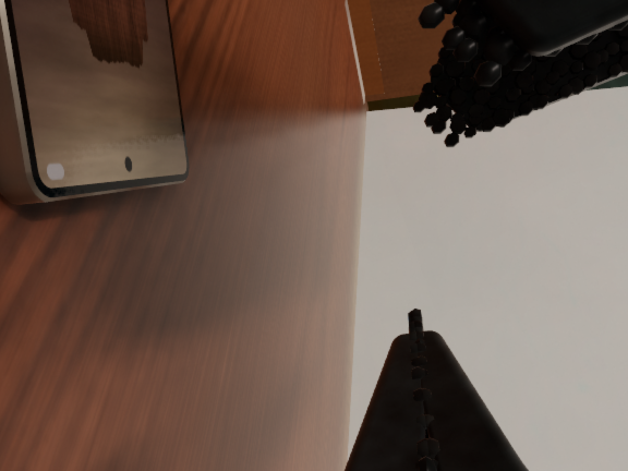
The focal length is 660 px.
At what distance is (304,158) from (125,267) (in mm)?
233

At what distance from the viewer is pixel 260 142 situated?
30.9 centimetres

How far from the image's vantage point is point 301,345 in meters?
0.354

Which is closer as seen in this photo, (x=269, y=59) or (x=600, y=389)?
(x=269, y=59)

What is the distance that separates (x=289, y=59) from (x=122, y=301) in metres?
0.242

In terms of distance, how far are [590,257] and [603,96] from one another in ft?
0.739

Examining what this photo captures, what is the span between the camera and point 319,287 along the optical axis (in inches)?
16.19

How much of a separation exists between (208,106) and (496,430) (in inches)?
8.08

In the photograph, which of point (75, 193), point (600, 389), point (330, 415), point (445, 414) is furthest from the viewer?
point (600, 389)

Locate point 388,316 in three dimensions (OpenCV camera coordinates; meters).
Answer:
(0.060, 0.066, 0.528)

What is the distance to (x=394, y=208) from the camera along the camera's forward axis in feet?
2.006

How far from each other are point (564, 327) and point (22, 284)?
1.428ft

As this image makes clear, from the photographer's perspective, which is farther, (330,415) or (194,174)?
(330,415)

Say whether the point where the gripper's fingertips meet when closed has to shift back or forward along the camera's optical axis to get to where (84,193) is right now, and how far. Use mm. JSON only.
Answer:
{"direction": "forward", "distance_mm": 48}

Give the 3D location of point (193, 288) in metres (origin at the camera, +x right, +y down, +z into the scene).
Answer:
(-0.040, 0.017, 0.219)

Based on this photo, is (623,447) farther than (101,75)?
Yes

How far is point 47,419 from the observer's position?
14.0 centimetres

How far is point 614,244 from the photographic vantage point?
1.747ft

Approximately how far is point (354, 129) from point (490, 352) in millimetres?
250

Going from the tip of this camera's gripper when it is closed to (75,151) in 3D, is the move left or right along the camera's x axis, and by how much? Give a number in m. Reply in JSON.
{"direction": "left", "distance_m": 0.065}

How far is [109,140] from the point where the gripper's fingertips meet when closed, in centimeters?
9.5

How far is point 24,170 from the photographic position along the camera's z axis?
12.7 centimetres

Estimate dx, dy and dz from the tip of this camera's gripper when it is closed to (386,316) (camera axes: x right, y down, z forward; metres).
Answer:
(0.044, 0.050, 0.432)

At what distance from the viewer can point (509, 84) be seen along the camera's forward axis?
126 mm

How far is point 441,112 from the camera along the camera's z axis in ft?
0.417

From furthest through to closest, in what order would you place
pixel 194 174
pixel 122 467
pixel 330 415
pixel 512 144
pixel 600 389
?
pixel 512 144
pixel 600 389
pixel 330 415
pixel 194 174
pixel 122 467

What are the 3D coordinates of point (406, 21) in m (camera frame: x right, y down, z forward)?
(0.092, -0.214, 0.652)
